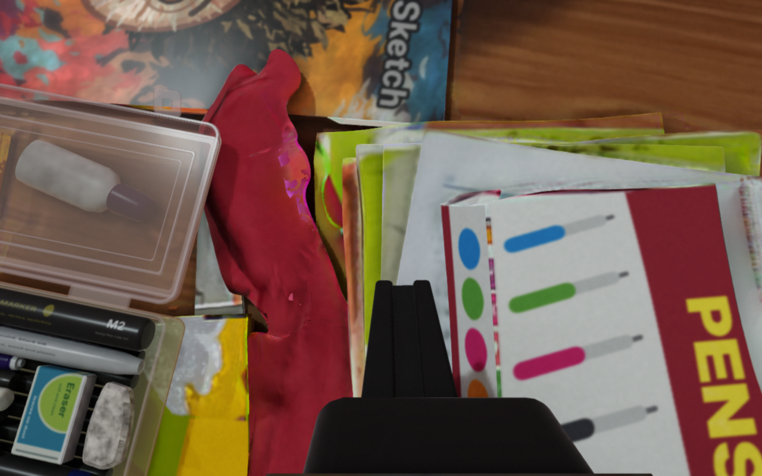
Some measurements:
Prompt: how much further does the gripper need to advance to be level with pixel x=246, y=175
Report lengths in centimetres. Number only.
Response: 11.6

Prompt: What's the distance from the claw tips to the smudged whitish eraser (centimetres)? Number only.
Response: 15.0

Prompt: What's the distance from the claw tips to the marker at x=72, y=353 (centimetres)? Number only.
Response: 16.2

